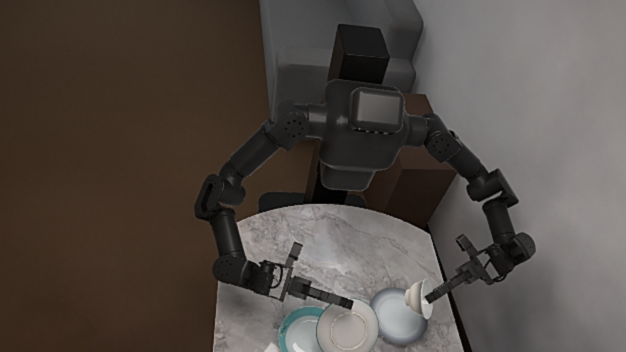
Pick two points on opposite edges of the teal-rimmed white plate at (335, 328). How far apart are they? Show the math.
Real size ~ 18.7 cm
Edges: (316, 330), (379, 330)
Size in the image = 379 - 316 = 63 px
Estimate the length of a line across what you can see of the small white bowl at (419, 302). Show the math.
Real size ~ 9.3 cm
Edges: (419, 282), (419, 314)
Size in the image = 314 - 282 = 32 px
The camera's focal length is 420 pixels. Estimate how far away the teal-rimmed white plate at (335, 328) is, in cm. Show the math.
Depth = focal length * real size / size in the image = 420 * 18.7 / 63 = 124.7 cm
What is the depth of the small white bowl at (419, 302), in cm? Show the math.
Depth = focal length * real size / size in the image = 420 * 9.3 / 32 = 122.1 cm
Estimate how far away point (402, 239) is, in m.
1.625
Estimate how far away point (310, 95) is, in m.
2.631
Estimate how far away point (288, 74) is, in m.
2.486
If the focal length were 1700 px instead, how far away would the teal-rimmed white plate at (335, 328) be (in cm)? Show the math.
Depth = focal length * real size / size in the image = 1700 * 18.7 / 63 = 504.6 cm
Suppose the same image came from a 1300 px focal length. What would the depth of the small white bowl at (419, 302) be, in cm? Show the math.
Depth = focal length * real size / size in the image = 1300 * 9.3 / 32 = 377.8 cm
